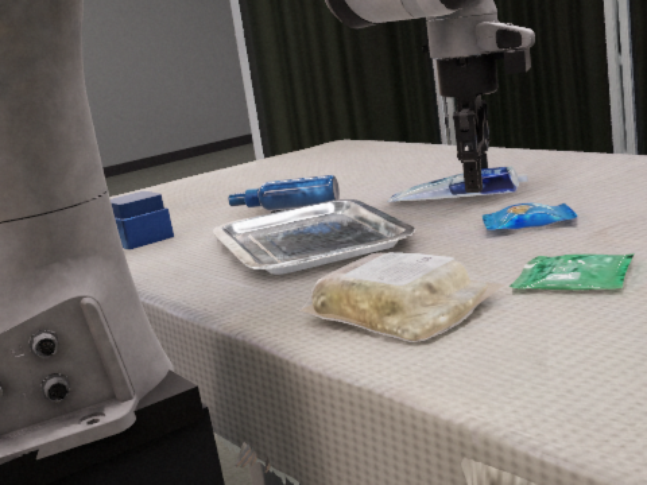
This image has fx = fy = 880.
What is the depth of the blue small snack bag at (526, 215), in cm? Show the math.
Physical size ≈ 10.2 cm
Edge pixels: (482, 219), (573, 211)
Apparent size = √((573 - 482)² + (219 - 211)²) = 91 px
Depth = focal length × physical size / apparent size = 880 × 10.2 / 91 = 98.6 cm
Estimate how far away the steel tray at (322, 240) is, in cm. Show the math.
Physical size ≈ 19.1 cm
Edge pixels: (231, 253), (395, 218)
Apparent size = √((395 - 231)² + (253 - 218)²) = 168 px
Depth = focal length × physical size / apparent size = 880 × 19.1 / 168 = 100.0 cm
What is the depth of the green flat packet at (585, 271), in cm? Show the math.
Physical size ≈ 9.6 cm
Edge pixels: (521, 271), (626, 271)
Apparent size = 626 - 521 = 105 px
Depth = focal length × physical size / apparent size = 880 × 9.6 / 105 = 80.5 cm
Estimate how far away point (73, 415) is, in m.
0.566
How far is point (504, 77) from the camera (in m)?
1.862
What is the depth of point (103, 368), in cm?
57.1
